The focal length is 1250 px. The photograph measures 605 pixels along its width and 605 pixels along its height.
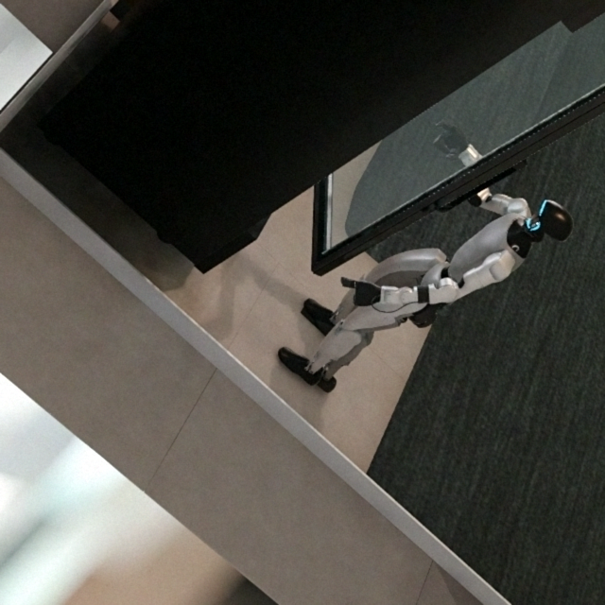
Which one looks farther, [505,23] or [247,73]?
[247,73]

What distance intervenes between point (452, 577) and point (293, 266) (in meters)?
1.409

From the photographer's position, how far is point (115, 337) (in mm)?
4411

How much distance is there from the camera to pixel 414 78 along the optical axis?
363.7 cm

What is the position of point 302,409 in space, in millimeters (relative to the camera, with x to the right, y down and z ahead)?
(2, 416, 4837)

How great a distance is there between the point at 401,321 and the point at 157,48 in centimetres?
131.3

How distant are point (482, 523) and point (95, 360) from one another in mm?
1877

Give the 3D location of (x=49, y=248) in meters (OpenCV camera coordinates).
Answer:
(-0.886, -0.191, 4.370)

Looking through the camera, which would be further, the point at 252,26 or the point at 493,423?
the point at 493,423

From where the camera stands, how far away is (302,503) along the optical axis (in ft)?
15.335

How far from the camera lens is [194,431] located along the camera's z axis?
4.480 meters

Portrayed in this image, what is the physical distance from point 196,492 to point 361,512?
76.5cm

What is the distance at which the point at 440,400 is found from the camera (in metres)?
5.337

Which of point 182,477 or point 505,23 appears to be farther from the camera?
point 182,477

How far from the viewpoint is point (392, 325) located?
449.8cm

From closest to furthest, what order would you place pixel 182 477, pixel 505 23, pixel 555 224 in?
pixel 505 23
pixel 555 224
pixel 182 477

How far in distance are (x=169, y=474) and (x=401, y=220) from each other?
119.5 cm

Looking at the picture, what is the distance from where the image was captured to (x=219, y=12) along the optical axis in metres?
3.724

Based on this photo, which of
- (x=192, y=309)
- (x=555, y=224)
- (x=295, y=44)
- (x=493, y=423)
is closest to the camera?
(x=295, y=44)

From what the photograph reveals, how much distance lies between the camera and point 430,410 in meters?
5.275

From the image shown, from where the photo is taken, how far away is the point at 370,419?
5.042 m

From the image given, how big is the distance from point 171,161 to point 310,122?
593 millimetres

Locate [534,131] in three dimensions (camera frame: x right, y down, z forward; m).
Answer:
(0.695, -0.511, 3.735)
